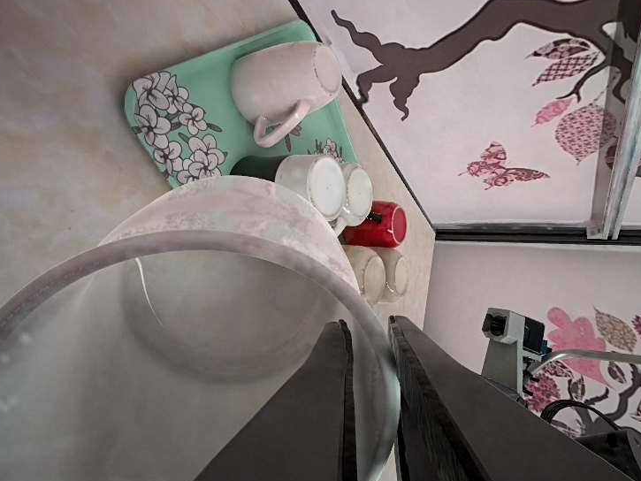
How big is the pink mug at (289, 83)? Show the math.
Actual size ≈ 12.1 cm
Opposite edges: (239, 110), (336, 58)
Size in pixels = √((336 - 239)² + (110 - 58)²) = 110 px
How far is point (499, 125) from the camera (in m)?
0.654
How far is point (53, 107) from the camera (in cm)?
24.0
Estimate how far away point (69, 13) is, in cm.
24.9
